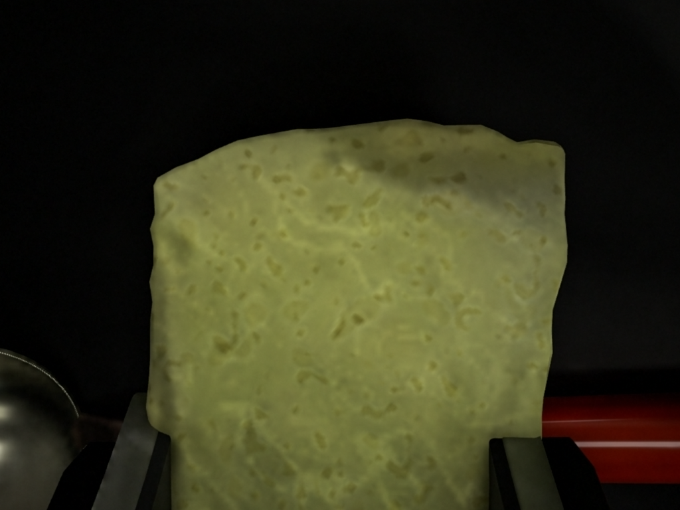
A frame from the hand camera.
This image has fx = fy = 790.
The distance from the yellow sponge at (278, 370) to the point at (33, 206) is 0.063 m.
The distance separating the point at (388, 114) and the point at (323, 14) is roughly 0.020 m.
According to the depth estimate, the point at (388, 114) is 0.133 m from the camera.
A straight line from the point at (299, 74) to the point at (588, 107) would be 0.049 m long.
